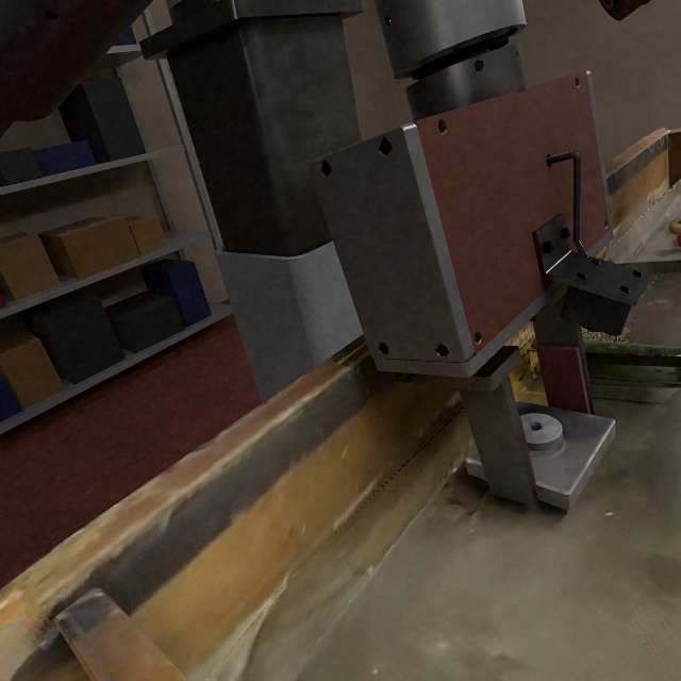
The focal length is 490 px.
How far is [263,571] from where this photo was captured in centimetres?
18.5

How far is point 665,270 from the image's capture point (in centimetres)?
44.3

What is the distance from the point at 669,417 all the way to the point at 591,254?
4.22 inches

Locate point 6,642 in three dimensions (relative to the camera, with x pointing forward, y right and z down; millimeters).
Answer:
(129, -87, 79)

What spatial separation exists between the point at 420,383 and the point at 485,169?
0.086 meters

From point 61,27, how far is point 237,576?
230mm

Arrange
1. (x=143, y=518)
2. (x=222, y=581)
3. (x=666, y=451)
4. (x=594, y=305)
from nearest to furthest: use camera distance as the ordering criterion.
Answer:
(x=143, y=518)
(x=222, y=581)
(x=594, y=305)
(x=666, y=451)

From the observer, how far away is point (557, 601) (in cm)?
19.0

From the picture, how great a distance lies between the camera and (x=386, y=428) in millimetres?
235

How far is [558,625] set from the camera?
0.596ft

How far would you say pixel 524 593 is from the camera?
0.646ft

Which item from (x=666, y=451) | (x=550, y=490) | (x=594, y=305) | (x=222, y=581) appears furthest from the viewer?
(x=666, y=451)

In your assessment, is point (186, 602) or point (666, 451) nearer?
point (186, 602)

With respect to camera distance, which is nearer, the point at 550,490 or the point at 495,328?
the point at 495,328

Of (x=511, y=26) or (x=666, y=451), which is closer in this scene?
(x=511, y=26)

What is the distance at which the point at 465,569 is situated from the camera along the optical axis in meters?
0.214

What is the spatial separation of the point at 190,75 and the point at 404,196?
1.226ft

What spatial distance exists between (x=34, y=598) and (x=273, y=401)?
0.321ft

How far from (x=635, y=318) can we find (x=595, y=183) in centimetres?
18.4

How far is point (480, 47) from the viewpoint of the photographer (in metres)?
0.179

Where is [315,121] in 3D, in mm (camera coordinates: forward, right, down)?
(439, -22, -194)

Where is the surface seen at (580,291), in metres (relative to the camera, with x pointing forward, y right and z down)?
(0.196, 0.095, -0.020)

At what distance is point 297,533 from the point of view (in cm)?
19.7
